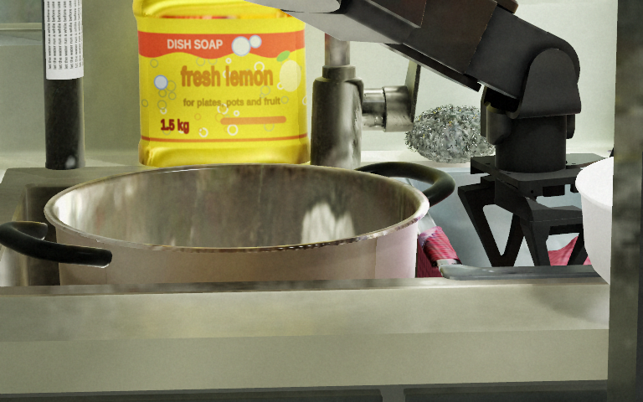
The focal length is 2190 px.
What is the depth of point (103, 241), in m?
1.595
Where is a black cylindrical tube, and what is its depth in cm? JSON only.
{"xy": [63, 131], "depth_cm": 190.3}
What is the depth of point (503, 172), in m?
1.737
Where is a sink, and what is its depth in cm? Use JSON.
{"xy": [44, 282], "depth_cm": 191.2}
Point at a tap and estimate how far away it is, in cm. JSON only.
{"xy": [402, 103], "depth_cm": 192.5}
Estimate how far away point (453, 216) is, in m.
1.912
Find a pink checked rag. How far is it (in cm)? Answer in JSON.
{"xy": [437, 252], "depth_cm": 161.8}
